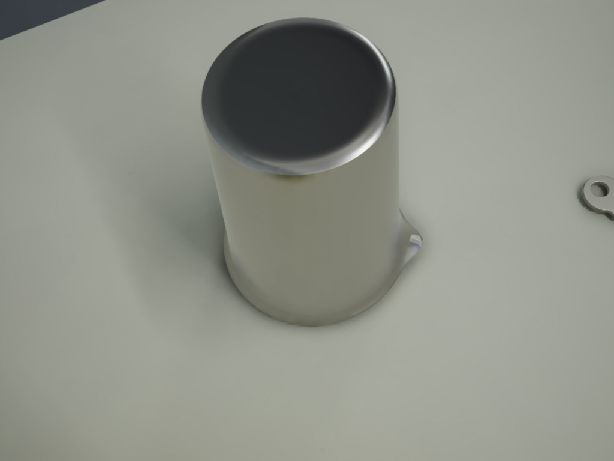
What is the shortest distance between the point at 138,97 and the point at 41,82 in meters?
0.040

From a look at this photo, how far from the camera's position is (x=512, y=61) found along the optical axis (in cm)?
25.8

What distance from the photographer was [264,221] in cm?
16.9

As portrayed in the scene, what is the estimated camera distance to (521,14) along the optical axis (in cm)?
26.8

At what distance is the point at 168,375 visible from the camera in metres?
0.213

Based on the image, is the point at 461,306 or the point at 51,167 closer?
the point at 461,306

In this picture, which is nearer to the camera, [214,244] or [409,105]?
[214,244]

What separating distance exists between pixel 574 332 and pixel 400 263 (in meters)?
0.057

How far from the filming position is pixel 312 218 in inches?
6.46

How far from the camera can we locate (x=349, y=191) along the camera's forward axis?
0.159 meters

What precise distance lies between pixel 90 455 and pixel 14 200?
96mm

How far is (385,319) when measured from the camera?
8.53 inches

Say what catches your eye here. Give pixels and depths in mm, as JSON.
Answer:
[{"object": "small key", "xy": [607, 182], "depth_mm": 230}, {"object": "silver metal cup", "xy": [334, 228], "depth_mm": 170}]

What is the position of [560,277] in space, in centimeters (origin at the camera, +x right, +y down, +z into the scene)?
(8.0, 1.5, 21.9)

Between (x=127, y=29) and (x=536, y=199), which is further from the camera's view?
(x=127, y=29)

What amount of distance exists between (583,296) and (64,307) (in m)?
0.165

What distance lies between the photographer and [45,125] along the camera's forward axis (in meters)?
0.258

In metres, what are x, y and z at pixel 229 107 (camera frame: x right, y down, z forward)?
(-0.018, -0.028, 0.158)
